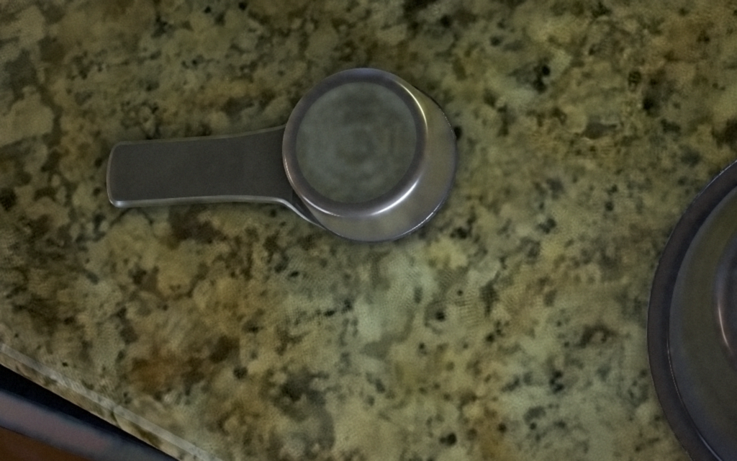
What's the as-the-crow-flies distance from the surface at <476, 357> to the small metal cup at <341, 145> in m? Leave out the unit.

0.086

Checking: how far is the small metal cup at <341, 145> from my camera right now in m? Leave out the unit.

0.956

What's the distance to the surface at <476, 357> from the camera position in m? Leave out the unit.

0.953

